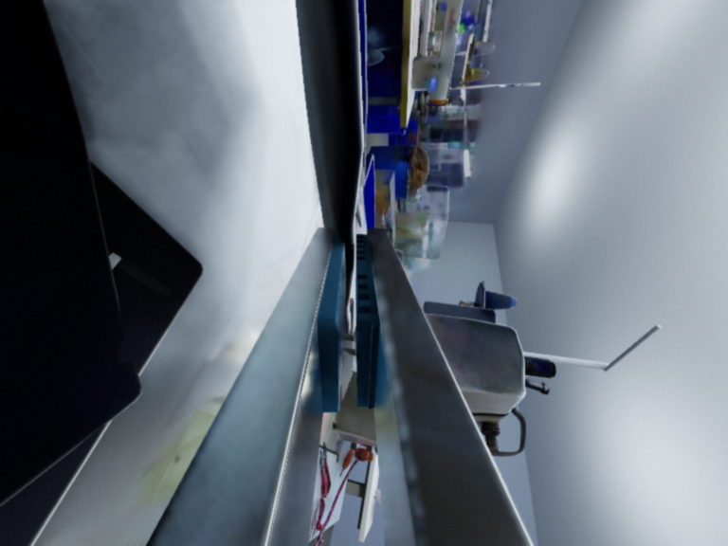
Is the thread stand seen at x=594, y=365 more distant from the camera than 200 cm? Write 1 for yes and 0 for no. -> 0
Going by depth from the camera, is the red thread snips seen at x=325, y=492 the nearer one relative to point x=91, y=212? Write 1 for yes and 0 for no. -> 0
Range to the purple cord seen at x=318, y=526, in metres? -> 0.415 m
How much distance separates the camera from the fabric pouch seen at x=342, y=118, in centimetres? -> 4.9 cm
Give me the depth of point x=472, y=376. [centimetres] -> 21.8 cm
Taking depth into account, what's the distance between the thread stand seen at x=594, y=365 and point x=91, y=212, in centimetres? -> 105.8 cm
